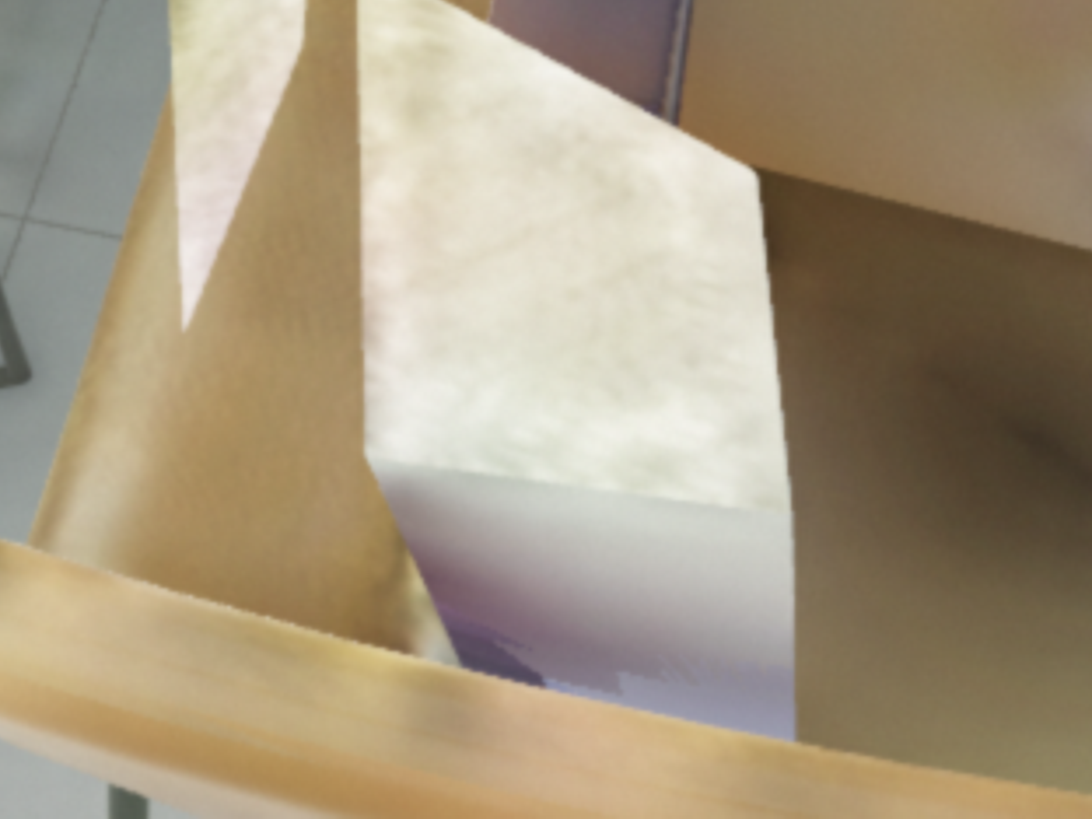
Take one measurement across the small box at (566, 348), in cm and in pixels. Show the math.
Physical size ≈ 8.8 cm
Edges: (364, 352), (773, 344)
Apparent size = √((773 − 364)² + (352 − 344)²) = 409 px
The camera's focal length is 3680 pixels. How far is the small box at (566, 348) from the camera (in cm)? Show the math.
Depth = focal length × physical size ÷ apparent size = 3680 × 8.8 ÷ 409 = 79.2 cm
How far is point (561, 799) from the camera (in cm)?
73.3
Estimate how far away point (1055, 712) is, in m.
1.01
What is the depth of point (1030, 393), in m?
1.08
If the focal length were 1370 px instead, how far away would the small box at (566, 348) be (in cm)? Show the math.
Depth = focal length × physical size ÷ apparent size = 1370 × 8.8 ÷ 409 = 29.5 cm
